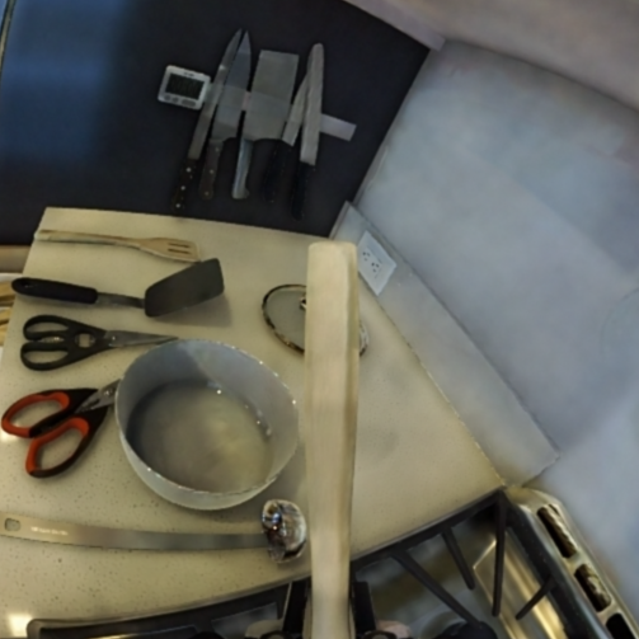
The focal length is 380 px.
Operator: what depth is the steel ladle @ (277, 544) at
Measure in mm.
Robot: 316 mm or so.
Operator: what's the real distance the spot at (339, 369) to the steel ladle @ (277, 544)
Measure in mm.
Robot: They're about 271 mm apart.
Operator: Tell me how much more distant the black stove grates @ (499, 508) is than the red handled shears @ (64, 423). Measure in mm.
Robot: Around 84 mm, I think.
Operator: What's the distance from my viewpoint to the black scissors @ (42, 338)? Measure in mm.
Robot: I'd say 370 mm.
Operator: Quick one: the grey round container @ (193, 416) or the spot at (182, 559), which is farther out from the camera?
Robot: Looks like the grey round container @ (193, 416).
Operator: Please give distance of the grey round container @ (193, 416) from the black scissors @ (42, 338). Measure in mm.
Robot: About 208 mm.
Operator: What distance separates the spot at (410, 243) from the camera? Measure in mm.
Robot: That's 703 mm.
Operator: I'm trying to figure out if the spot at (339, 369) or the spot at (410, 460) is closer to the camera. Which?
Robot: That would be the spot at (339, 369).
